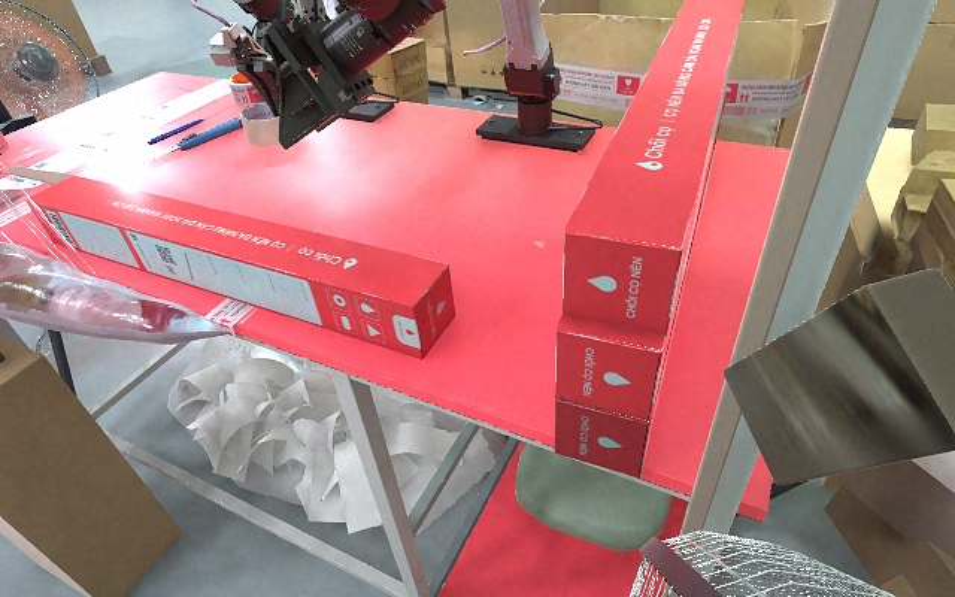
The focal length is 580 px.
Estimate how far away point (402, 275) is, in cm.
64.1
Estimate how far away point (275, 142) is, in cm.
102.0
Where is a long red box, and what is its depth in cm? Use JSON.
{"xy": [625, 209], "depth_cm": 41.6}
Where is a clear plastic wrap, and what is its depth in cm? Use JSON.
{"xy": [136, 317], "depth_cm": 73.5}
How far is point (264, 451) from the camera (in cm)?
150.5
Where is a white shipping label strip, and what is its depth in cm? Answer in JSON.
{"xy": [169, 108], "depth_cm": 133.9}
